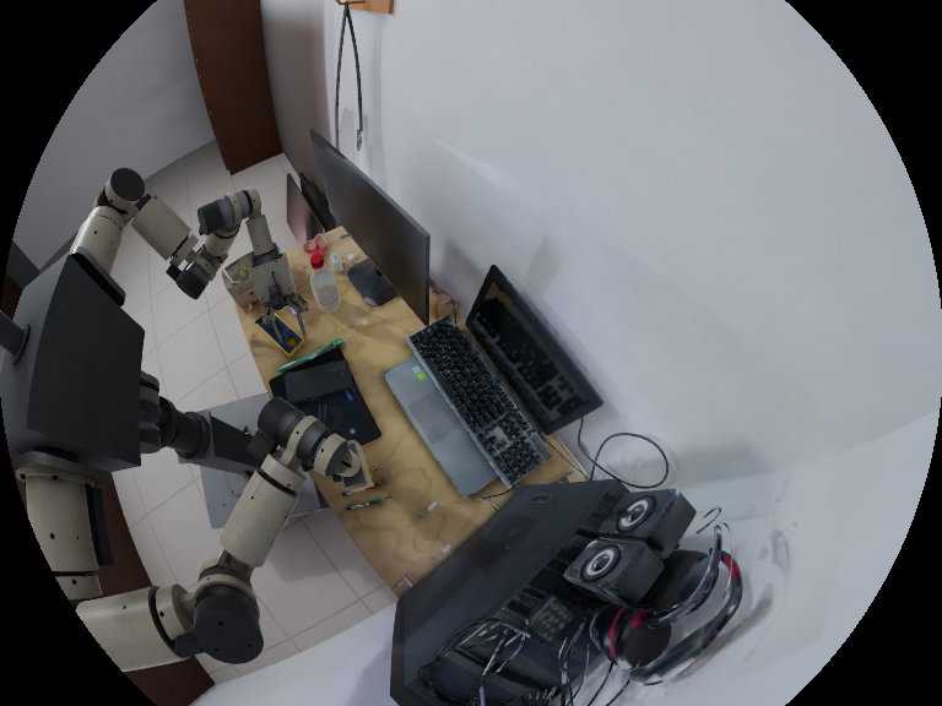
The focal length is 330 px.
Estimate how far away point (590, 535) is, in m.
0.35
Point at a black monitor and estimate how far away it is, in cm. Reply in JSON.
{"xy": [352, 189], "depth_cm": 61.3}
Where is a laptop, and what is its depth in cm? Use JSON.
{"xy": [558, 405], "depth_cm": 68.6}
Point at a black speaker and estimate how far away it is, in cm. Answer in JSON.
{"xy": [654, 515], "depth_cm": 28.0}
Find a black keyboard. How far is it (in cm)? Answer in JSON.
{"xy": [505, 423], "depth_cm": 75.5}
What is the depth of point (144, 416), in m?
0.43
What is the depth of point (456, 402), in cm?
75.0
